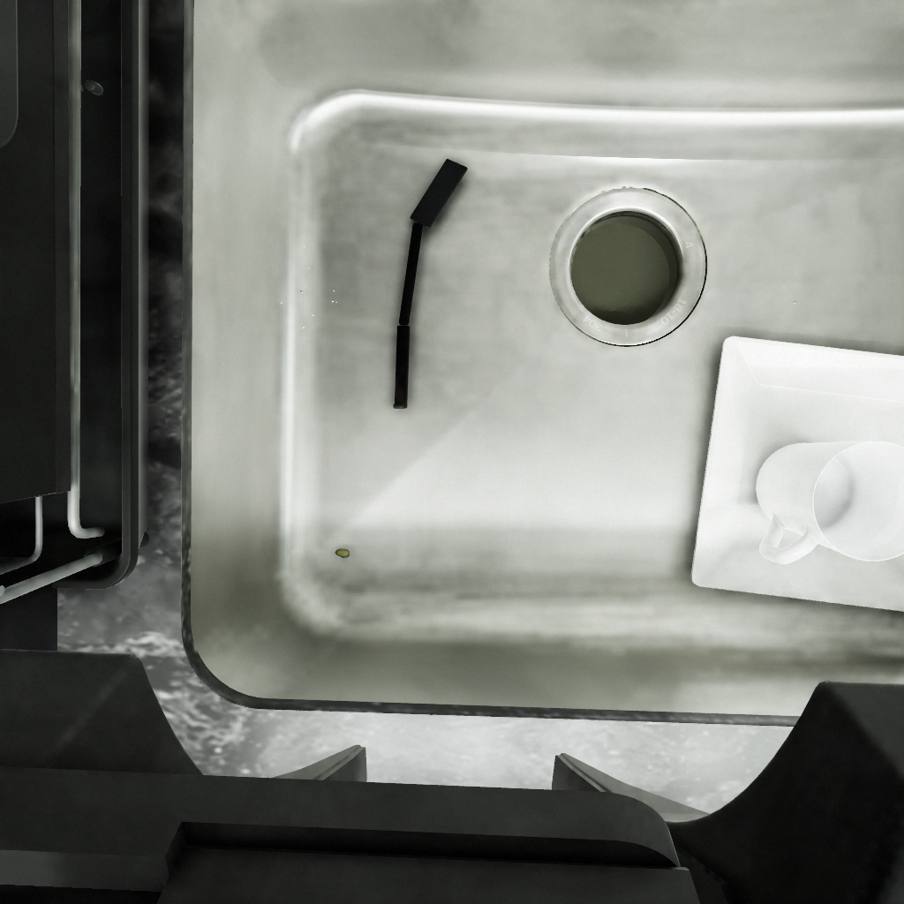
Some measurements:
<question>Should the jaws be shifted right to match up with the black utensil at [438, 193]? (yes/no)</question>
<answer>no</answer>
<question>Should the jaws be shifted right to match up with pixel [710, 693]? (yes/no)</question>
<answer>yes</answer>
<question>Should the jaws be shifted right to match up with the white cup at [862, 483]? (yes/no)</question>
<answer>yes</answer>
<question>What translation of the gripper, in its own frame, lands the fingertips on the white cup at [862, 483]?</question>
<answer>It's 27.5 cm to the right, 5.2 cm down and 27.5 cm forward in the gripper's frame.</answer>
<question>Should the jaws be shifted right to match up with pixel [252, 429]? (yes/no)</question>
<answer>no</answer>
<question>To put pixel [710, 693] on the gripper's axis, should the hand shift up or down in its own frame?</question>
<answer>In the end effector's frame, the vertical direction toward pixel [710, 693] is down.</answer>
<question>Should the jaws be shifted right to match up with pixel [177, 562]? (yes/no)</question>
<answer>no</answer>
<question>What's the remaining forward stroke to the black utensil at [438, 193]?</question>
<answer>That'd be 36.3 cm.</answer>
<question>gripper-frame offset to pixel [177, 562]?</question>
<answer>In gripper coordinates, the offset from the fingertips to pixel [177, 562] is 14.8 cm to the left, 4.3 cm down and 15.0 cm forward.</answer>
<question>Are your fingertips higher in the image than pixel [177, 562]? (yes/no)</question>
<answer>No.</answer>
